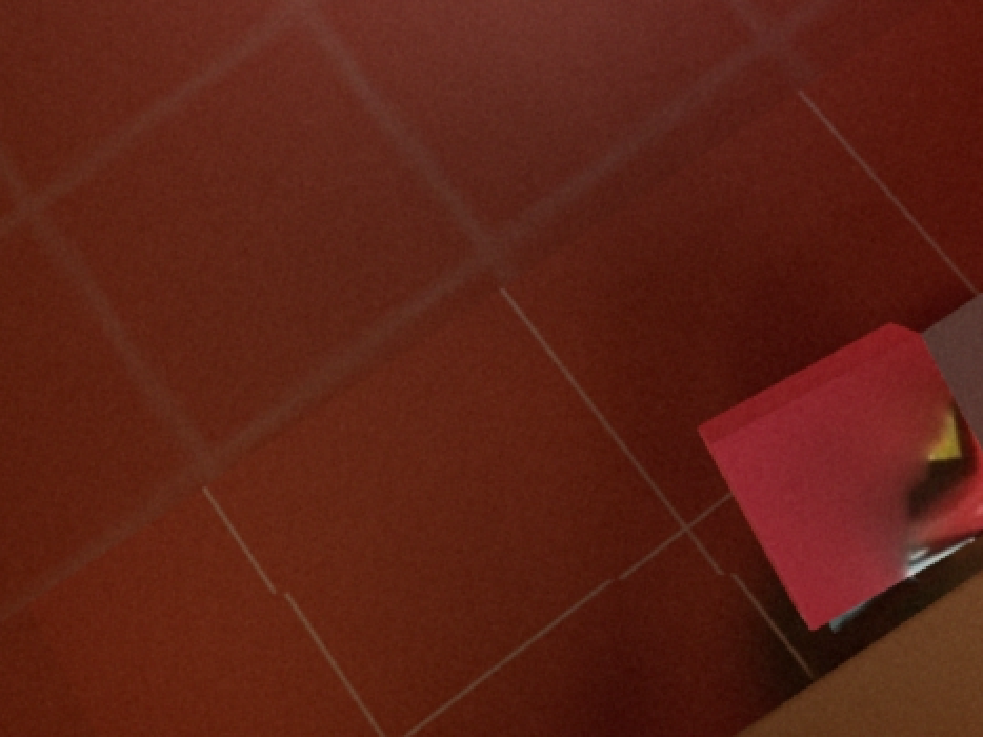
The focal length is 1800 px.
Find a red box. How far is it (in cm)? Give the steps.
Position in the image: (887, 447)
Opposite edges: (751, 530), (961, 415)
Size in the image = √((961 − 751)² + (530 − 415)²) = 239 px
True size ≈ 17.5 cm
Depth = focal length × true size / size in the image = 1800 × 17.5 / 239 = 131.8 cm
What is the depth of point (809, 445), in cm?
131.5
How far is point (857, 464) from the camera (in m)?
1.318
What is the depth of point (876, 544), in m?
1.327
